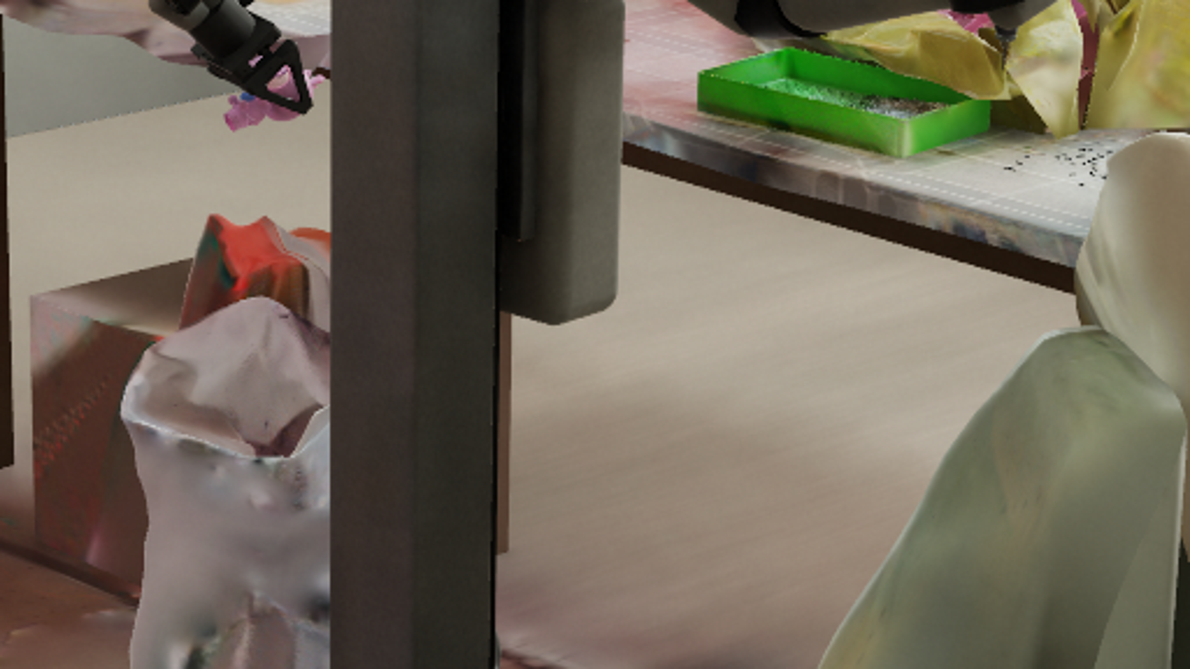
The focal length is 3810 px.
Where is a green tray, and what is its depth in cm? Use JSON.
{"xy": [768, 98], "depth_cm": 357.9}
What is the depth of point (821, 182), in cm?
345.6
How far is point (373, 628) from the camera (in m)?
3.232
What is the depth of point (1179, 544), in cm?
307.4
